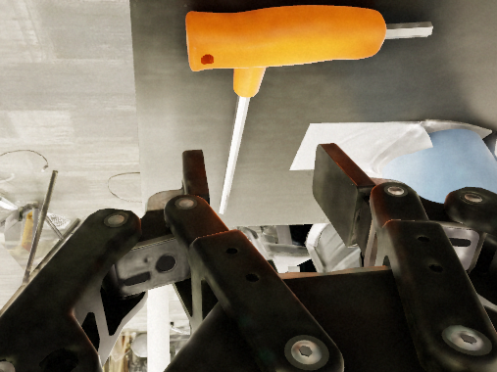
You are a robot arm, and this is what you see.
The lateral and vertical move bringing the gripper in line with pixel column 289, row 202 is five centimetres right and nine centimetres down.
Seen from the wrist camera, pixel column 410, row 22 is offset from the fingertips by seven centimetres right.
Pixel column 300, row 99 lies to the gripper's right.
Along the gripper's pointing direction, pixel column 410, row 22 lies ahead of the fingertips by three centimetres.
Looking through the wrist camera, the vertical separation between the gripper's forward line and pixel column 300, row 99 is one centimetre up.
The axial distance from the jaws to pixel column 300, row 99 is six centimetres.
